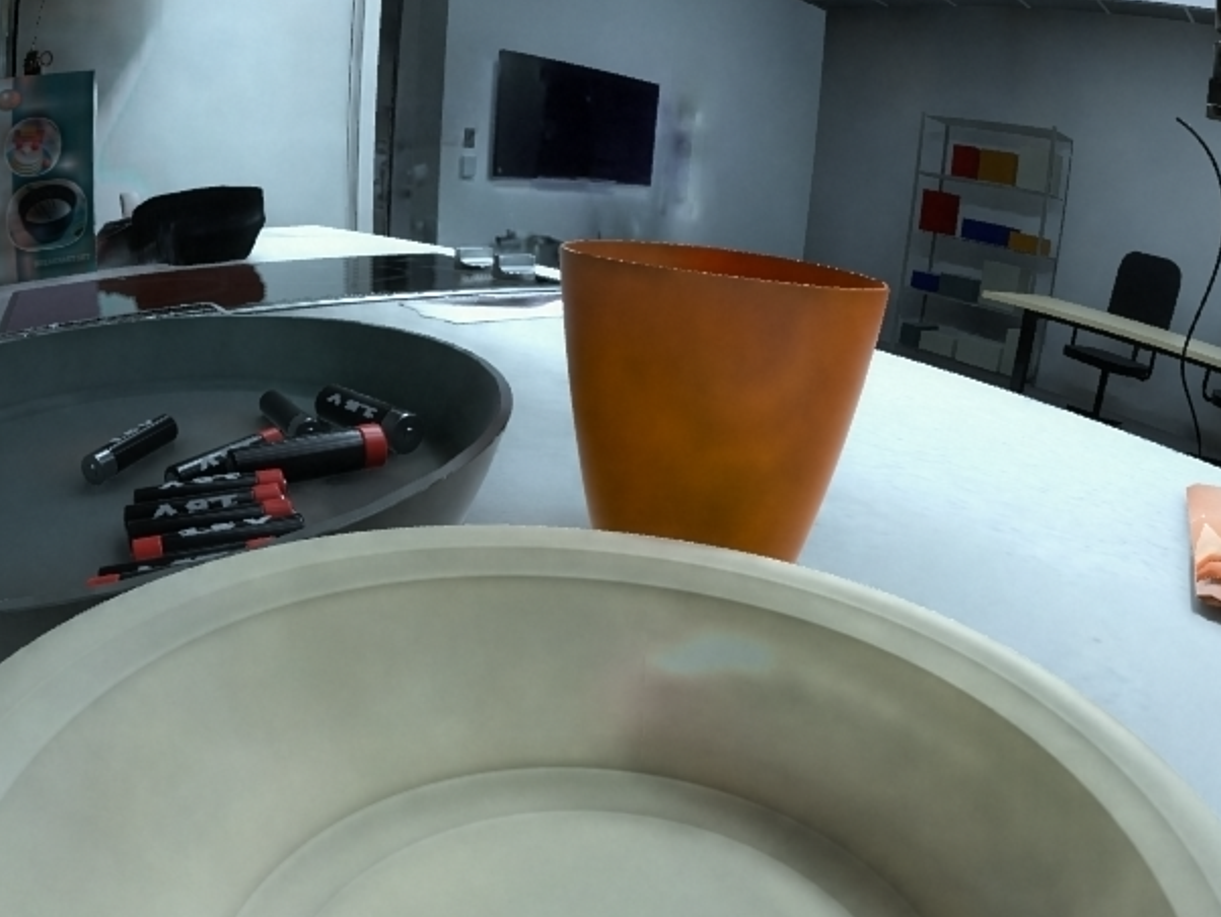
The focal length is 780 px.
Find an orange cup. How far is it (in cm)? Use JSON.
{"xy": [660, 362], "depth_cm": 14.9}
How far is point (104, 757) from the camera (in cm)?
7.7
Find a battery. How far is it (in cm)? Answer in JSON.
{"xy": [289, 451], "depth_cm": 21.7}
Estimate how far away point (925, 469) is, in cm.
29.6
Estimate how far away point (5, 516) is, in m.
0.188
